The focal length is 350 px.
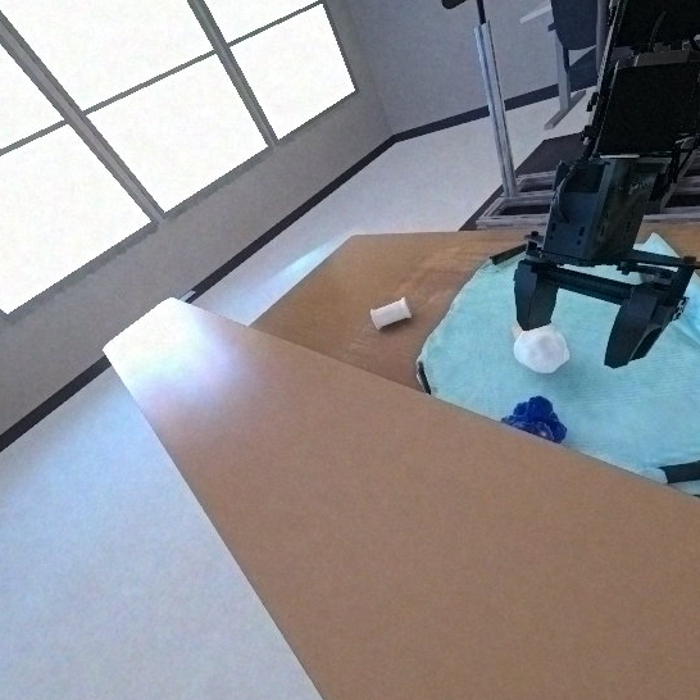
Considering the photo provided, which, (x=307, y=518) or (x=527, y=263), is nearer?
(x=307, y=518)

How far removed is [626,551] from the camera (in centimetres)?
10.8

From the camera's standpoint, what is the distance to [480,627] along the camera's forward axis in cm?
11.3

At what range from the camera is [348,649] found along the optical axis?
127mm

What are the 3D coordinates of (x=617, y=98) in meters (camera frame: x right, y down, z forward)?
(0.115, -0.108, 0.146)

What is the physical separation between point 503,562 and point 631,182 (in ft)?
0.604

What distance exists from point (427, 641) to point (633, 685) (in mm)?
59

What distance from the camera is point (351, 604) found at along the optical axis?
0.137 m

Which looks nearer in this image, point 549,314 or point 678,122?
point 678,122

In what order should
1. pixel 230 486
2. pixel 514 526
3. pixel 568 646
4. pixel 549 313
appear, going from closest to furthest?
pixel 568 646
pixel 514 526
pixel 230 486
pixel 549 313

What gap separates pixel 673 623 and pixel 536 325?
0.185 meters

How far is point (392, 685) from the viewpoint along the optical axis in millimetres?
113

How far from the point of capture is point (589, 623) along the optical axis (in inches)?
3.97

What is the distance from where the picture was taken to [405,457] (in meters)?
0.174

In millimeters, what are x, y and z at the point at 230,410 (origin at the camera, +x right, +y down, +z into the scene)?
(-92, 48, 279)

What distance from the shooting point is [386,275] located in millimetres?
604

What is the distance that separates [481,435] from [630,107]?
0.513 feet
